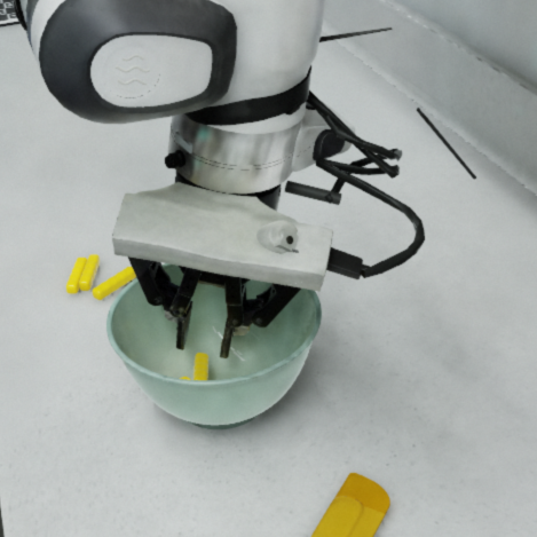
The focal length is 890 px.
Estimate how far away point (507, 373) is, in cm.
73.2
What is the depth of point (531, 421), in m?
0.684
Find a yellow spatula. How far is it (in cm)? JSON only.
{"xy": [355, 520], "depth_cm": 61.0}
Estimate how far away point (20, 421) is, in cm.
73.0
